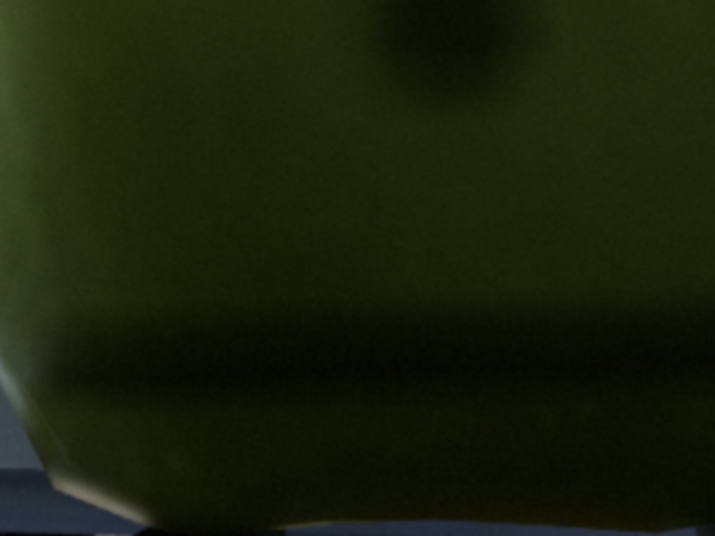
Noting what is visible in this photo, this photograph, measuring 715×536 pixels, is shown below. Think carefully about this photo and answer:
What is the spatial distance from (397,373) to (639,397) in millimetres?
21

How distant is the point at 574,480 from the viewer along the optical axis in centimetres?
10.3

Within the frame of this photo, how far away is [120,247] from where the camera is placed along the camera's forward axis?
0.104m

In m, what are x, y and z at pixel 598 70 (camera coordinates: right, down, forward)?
(0.020, -0.017, 0.095)

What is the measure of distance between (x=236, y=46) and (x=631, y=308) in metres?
0.040

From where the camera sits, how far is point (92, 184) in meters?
0.104

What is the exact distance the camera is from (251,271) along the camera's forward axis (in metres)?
0.102

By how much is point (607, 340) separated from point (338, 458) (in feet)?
0.087

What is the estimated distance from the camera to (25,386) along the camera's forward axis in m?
0.109

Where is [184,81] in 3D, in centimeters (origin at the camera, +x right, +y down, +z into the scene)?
(-1.4, -1.6, 10.1)

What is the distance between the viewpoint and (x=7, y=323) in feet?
0.357

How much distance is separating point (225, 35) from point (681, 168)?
40 millimetres

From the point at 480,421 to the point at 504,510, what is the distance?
1.0cm

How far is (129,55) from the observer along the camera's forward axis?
10.1 cm

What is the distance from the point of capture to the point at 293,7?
0.327ft

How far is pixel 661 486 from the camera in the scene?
0.101 metres

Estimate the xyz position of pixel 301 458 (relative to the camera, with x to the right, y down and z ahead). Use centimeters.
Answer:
(-0.5, 1.7, 10.6)
